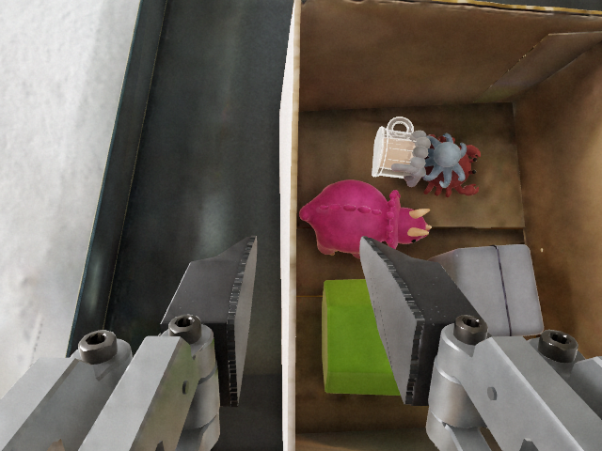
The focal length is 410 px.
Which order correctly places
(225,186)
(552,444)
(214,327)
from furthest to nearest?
(225,186), (214,327), (552,444)

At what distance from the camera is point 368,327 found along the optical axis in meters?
0.177

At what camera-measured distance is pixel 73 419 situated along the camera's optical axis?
5.3cm

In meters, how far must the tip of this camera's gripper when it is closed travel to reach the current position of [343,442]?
0.115

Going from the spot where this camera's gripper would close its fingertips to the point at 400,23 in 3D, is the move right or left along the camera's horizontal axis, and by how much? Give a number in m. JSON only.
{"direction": "right", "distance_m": 0.040}

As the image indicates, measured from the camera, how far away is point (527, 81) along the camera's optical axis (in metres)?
0.225

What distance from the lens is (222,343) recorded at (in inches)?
3.05

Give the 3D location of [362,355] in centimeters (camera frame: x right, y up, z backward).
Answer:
(2.6, -5.5, -17.5)

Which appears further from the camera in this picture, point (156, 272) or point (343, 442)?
point (156, 272)

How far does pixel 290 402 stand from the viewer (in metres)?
0.130

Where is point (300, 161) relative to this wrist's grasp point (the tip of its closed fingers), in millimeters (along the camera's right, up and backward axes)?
(-3, 43, -101)

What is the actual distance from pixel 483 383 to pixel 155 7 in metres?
0.269

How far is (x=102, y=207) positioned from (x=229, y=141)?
0.082 meters

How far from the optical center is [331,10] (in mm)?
171

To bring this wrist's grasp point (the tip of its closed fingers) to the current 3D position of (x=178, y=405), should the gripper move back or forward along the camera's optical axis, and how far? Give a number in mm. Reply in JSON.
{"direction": "back", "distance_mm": 80}

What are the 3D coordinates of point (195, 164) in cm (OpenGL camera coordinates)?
(-6.3, 3.6, -24.6)

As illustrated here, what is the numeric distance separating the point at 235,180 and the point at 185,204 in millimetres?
32

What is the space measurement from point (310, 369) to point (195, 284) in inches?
5.73

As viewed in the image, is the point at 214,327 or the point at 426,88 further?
the point at 426,88

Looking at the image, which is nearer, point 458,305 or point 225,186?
point 458,305

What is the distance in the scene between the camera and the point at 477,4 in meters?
0.166

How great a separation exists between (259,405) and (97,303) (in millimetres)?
101

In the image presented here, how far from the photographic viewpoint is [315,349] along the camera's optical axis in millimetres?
219

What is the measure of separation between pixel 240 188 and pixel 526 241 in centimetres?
17.0

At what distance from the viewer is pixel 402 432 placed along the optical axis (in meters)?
0.208

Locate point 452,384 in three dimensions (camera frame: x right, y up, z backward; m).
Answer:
(0.026, -0.027, -0.071)

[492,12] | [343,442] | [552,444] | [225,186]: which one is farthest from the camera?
[225,186]
